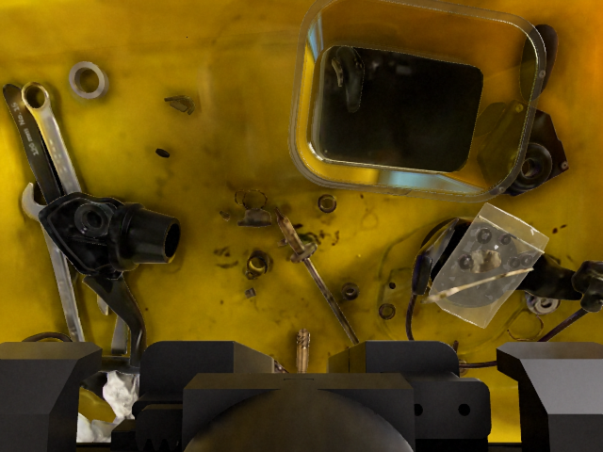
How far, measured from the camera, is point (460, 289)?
190mm

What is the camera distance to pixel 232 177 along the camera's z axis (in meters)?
0.204

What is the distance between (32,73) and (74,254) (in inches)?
3.98

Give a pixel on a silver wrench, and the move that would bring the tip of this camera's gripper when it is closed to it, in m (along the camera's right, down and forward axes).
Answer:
(55, 151), offset (-0.136, -0.113, 0.019)

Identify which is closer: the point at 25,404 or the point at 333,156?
the point at 25,404

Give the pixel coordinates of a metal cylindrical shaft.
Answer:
[302,352]

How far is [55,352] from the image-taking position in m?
0.092

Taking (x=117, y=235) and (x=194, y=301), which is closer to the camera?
(x=117, y=235)

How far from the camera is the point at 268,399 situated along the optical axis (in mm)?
69

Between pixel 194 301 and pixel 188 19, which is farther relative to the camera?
pixel 194 301

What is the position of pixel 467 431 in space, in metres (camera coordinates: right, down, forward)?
(0.042, 0.052, 0.088)

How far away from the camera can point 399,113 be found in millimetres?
189

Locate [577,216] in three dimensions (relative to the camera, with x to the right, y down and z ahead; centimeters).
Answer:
(16.7, -0.6, 21.1)

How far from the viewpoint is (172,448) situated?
8.8cm

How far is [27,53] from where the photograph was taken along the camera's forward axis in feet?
0.594

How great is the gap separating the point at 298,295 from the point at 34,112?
0.181 metres

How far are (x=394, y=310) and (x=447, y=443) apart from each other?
0.131 meters

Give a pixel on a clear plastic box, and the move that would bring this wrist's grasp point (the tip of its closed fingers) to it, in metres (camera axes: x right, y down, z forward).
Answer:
(480, 115), offset (0.096, -0.130, 0.011)

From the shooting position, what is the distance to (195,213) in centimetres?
20.9

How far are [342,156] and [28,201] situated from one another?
18.0cm
